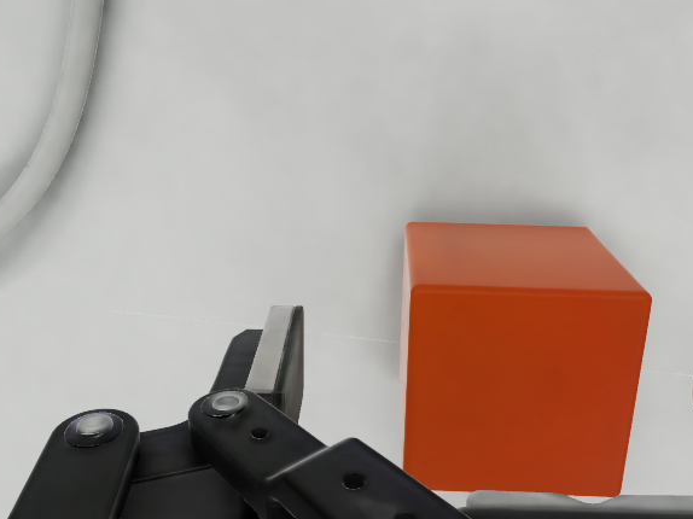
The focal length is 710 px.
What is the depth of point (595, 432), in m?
0.154
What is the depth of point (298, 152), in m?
0.186
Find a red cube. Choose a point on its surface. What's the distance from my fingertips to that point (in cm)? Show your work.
Where the fingertips would meet: at (492, 325), depth ≈ 16.6 cm
Red cube: at (517, 331), depth ≈ 14.7 cm
Forward = object depth − fingertip depth = 14.7 − 16.6 = -1.9 cm
Right of the fingertips ≈ 0.2 cm
Down from the fingertips ≈ -0.1 cm
Straight-line distance = √(forward² + right² + down²) = √((-1.9)² + 0.2² + (-0.1)²) = 1.9 cm
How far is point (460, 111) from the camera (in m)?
0.182
